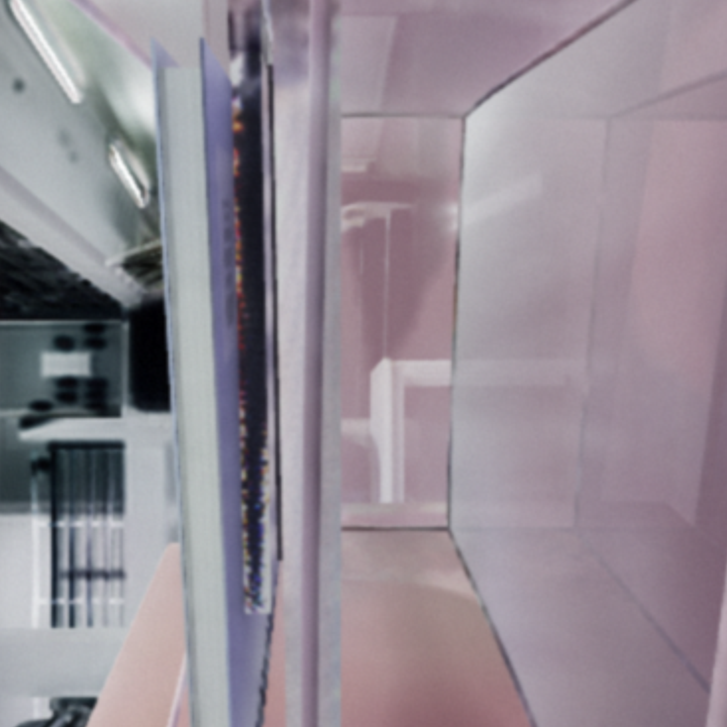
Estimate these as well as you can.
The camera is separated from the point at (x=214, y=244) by 5.9 in.
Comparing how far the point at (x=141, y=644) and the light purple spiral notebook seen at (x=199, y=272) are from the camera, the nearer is the light purple spiral notebook seen at (x=199, y=272).
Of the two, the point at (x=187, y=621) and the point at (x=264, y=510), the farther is the point at (x=264, y=510).
